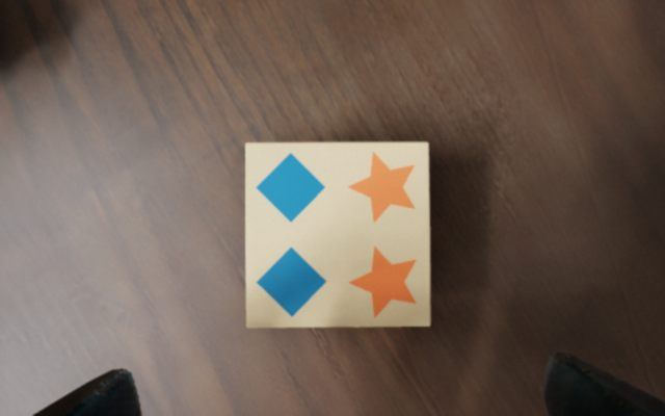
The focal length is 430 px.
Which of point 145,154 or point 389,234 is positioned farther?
point 145,154

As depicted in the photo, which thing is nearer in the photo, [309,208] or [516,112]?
[309,208]

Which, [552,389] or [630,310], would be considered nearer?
[552,389]

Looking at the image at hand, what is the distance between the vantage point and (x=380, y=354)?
6.47 inches

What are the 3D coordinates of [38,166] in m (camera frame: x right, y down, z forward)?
(-0.111, -0.016, 0.164)

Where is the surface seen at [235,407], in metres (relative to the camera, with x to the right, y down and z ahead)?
(-0.037, 0.075, 0.163)

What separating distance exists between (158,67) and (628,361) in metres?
0.211

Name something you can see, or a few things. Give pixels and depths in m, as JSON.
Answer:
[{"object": "toy cube", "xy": [369, 248], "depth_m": 0.115}]

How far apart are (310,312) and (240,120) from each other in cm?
8.4

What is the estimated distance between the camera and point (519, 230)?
165 millimetres

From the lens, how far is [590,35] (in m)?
0.167

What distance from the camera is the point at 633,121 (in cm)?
16.6

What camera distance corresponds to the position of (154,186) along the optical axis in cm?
16.4

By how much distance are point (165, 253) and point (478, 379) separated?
5.03 inches

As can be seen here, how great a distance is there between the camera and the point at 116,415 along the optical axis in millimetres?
83

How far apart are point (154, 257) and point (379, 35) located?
0.394ft

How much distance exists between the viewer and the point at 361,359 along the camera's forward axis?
16.4 cm

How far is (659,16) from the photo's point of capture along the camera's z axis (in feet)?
0.548
